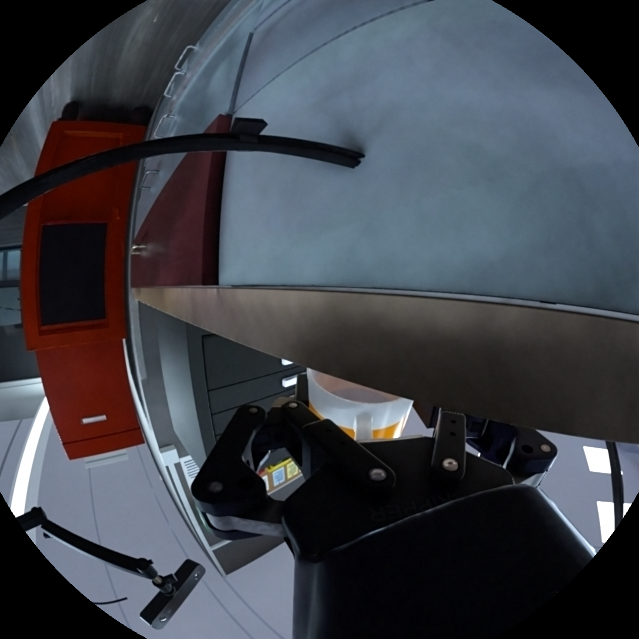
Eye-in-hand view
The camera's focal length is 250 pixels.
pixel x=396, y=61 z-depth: 0.063 meters
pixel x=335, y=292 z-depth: 0.098 meters
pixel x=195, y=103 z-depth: 0.226 meters
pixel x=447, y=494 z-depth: 0.058 meters
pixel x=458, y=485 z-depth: 0.061 meters
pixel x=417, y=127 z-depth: 0.067 meters
